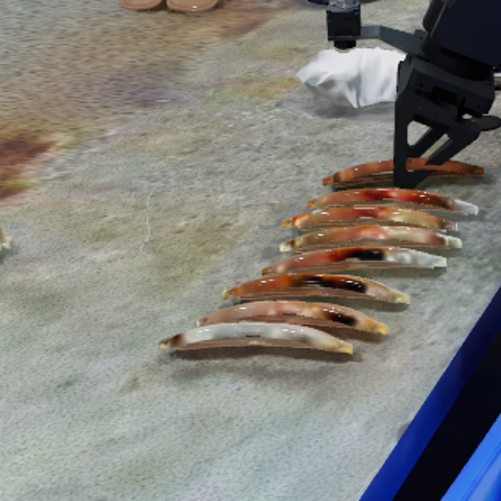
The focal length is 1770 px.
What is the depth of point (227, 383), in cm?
114.9
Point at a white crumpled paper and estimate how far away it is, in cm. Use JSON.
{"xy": [378, 67], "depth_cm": 155.7}
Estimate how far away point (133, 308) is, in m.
1.27
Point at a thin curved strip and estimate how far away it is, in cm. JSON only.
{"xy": [333, 311], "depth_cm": 116.3}
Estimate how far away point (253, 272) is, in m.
1.30
